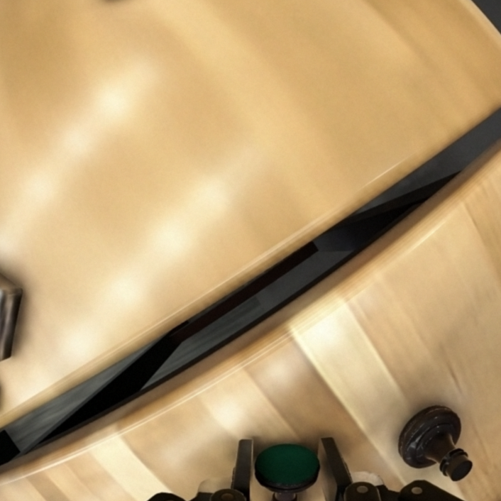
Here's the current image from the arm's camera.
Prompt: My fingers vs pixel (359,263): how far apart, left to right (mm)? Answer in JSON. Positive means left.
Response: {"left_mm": -36}

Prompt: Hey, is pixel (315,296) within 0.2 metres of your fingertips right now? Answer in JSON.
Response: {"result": true}

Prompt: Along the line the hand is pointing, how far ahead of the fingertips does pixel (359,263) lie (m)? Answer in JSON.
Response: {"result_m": 0.018}

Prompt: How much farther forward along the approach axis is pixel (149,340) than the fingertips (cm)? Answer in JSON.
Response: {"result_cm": 0.5}

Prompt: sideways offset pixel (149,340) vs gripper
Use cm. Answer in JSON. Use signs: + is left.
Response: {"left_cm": 6.2}

